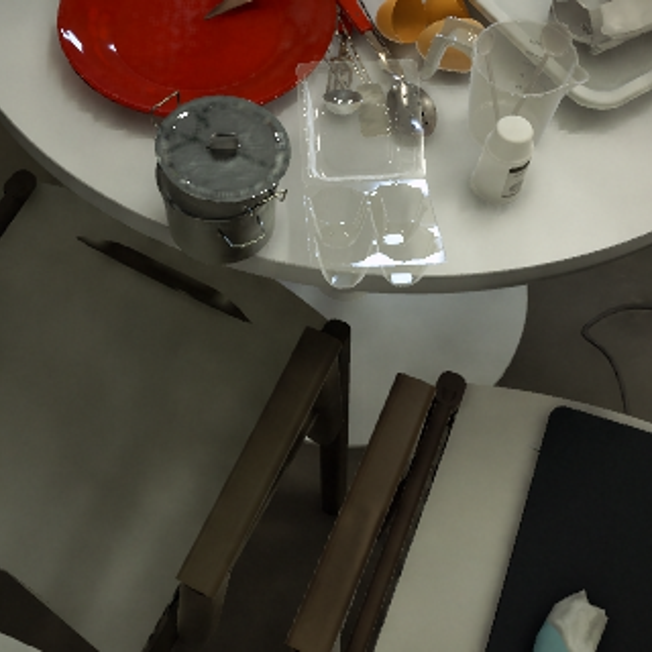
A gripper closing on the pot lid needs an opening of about 0.101 m.
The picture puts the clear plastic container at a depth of 0.844 m.
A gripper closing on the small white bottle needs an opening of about 0.038 m.
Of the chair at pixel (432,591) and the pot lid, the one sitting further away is the chair.
